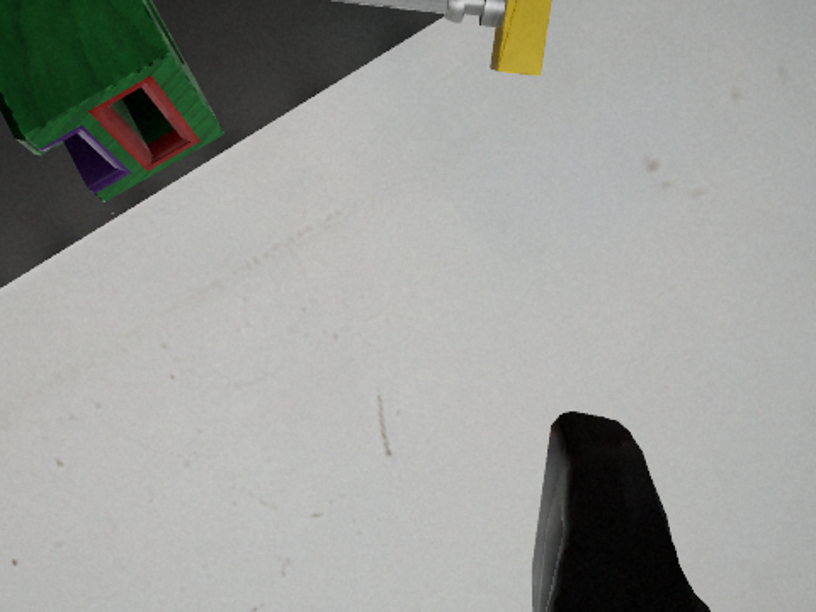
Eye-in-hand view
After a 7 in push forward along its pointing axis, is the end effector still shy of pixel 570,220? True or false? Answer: True.
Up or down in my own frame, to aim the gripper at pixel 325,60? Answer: Move down.
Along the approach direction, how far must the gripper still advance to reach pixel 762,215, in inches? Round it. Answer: Around 13 in forward.
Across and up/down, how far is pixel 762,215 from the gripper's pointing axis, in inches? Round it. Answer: Go 5 in right and 4 in down.
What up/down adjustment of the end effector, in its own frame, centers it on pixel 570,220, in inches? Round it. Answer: Shift 4 in down.
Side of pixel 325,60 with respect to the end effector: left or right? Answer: Pretty sure it's left.
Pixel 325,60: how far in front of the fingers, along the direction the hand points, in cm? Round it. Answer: 38 cm forward.
